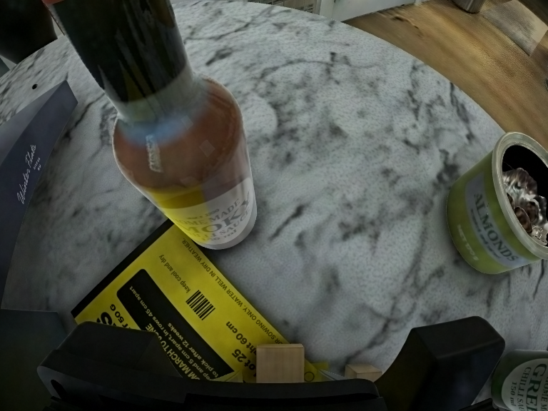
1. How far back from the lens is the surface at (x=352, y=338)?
~15.3 cm.
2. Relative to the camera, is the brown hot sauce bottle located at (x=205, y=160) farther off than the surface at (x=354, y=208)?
Nope.
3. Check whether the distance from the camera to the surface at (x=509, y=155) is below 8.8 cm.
Nope.
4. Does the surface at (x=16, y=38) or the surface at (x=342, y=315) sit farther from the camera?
The surface at (x=16, y=38).
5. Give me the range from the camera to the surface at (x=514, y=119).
~117.2 cm.
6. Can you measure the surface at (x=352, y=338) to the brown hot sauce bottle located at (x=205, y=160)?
~13.7 cm.
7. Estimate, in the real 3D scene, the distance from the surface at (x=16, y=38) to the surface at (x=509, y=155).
~70.0 cm.
